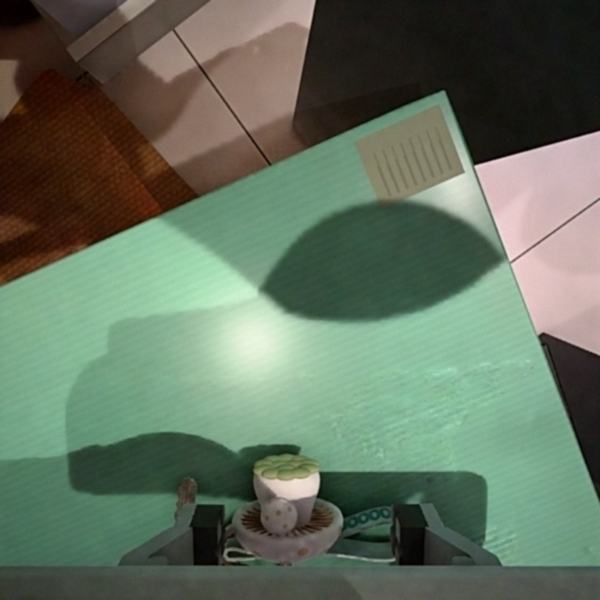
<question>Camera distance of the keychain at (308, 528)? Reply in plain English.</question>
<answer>It's about 7.4 in away.</answer>
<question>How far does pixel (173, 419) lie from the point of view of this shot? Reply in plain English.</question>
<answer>Maybe 8.3 in.</answer>
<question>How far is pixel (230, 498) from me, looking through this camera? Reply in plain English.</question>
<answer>Estimated at 8.5 in.</answer>
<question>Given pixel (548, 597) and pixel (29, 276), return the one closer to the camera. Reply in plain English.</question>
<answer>Closer: pixel (548, 597)</answer>
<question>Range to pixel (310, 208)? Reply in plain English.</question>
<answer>Depth: 7.8 in.</answer>
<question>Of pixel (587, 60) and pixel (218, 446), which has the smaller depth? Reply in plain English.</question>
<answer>Pixel (587, 60), by the look of it.</answer>
